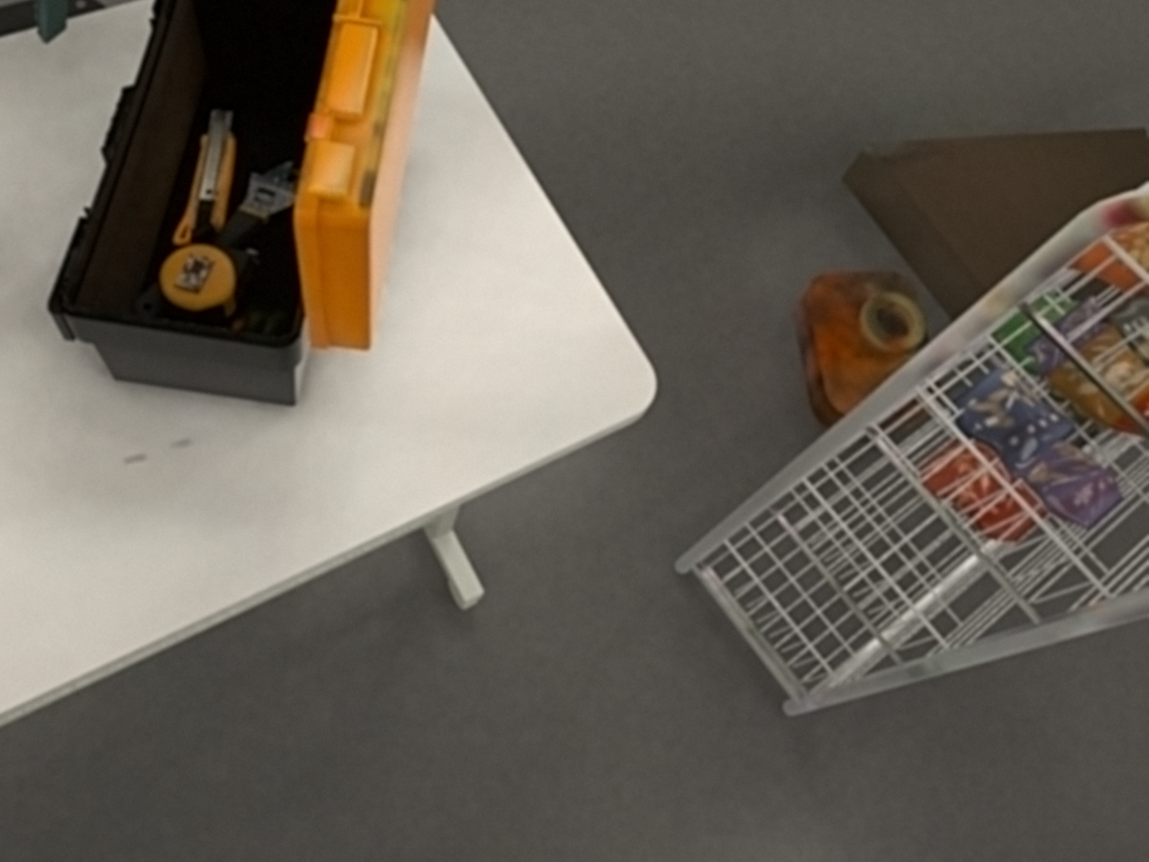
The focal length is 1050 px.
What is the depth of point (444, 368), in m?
0.91
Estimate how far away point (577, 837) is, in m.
1.45
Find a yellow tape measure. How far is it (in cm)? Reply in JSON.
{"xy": [210, 282], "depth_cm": 85.4}
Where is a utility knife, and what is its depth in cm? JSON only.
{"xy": [215, 156], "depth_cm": 94.3}
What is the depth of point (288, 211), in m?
0.94
